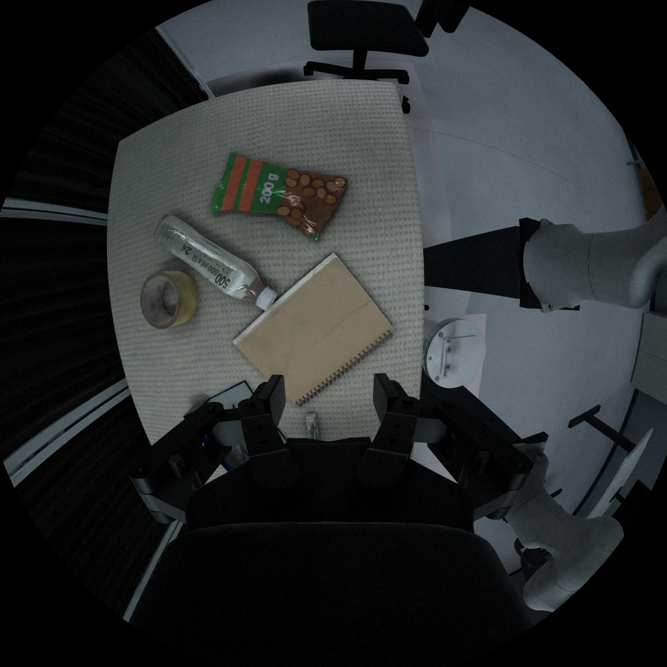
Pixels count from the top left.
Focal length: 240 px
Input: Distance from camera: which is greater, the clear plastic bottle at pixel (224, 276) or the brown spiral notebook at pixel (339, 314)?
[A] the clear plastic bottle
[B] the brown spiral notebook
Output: B
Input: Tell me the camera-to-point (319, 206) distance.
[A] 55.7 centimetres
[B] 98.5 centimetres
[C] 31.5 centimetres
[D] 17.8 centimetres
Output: C
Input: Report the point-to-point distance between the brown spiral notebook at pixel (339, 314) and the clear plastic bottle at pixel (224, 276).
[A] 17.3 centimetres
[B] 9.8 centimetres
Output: A
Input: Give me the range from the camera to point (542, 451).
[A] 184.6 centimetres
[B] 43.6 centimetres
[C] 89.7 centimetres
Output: B
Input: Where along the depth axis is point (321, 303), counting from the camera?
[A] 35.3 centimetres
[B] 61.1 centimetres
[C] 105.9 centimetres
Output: A
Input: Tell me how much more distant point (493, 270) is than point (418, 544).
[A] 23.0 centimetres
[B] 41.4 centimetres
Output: B
